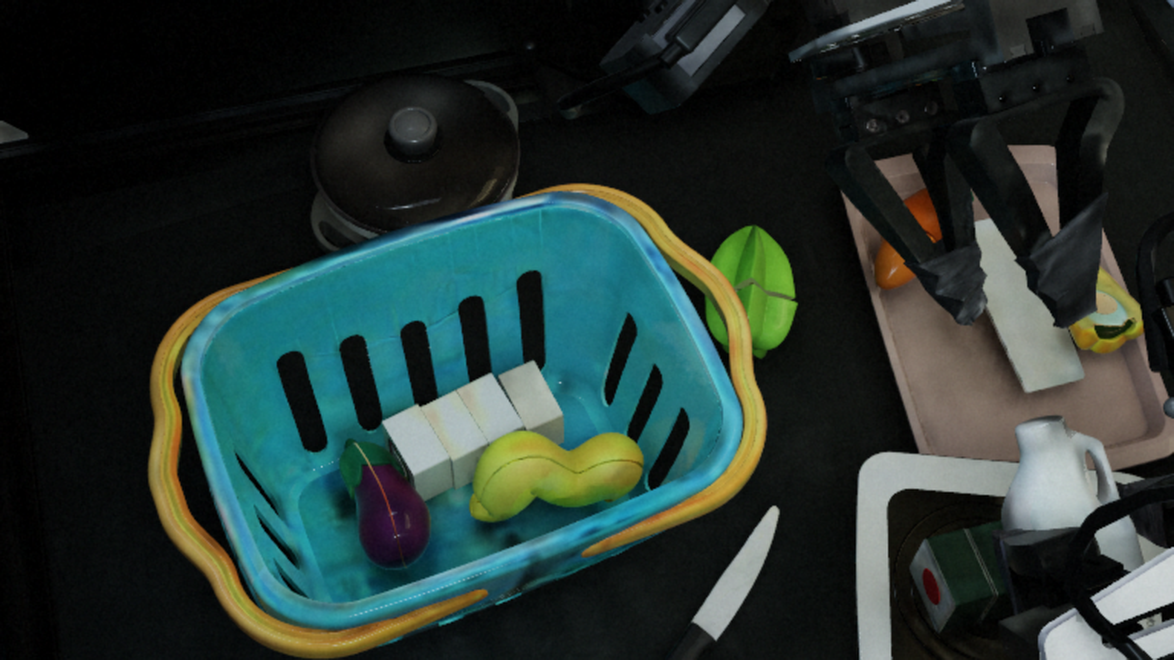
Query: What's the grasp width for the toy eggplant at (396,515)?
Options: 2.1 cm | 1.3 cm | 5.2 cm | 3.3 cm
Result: 3.3 cm
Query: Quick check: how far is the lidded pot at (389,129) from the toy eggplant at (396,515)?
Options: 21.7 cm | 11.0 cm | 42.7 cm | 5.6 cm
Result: 21.7 cm
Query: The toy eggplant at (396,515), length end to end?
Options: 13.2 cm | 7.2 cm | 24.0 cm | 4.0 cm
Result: 7.2 cm
